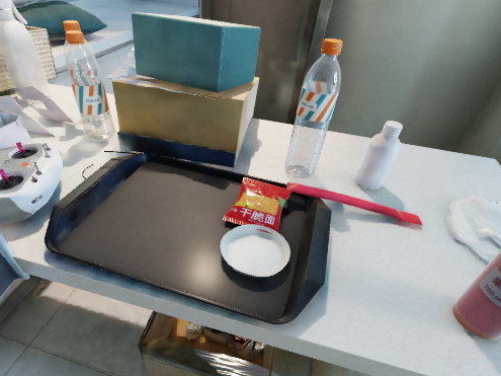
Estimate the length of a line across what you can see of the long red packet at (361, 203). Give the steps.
Actual size ≈ 25.4 cm
Edges: (286, 184), (420, 219)
Size in the image = √((420 − 286)² + (219 − 184)²) = 138 px
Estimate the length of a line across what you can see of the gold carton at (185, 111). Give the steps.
Actual size ≈ 29.0 cm
Edges: (114, 94), (248, 127)
Size in the image = √((248 − 114)² + (127 − 94)²) = 138 px
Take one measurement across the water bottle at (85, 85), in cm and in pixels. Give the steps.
Actual size ≈ 6.3 cm
Edges: (73, 89), (103, 80)
Size in the image = √((103 − 73)² + (89 − 80)²) = 31 px
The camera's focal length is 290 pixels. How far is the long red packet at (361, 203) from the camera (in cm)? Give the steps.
Distance = focal length × actual size / size in the image = 290 × 25.4 / 138 = 53.4 cm
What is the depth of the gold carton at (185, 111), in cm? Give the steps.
Distance = focal length × actual size / size in the image = 290 × 29.0 / 138 = 60.9 cm
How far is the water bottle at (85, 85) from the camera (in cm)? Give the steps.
Distance = focal length × actual size / size in the image = 290 × 6.3 / 31 = 58.9 cm
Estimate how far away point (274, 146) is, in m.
0.706
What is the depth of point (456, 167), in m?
0.682
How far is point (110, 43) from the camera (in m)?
1.409
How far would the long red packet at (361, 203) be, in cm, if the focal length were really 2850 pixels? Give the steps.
Distance = focal length × actual size / size in the image = 2850 × 25.4 / 138 = 524.6 cm
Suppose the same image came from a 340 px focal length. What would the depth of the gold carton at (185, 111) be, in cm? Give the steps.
Distance = focal length × actual size / size in the image = 340 × 29.0 / 138 = 71.4 cm
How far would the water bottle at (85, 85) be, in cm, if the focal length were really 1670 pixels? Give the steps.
Distance = focal length × actual size / size in the image = 1670 × 6.3 / 31 = 339.4 cm
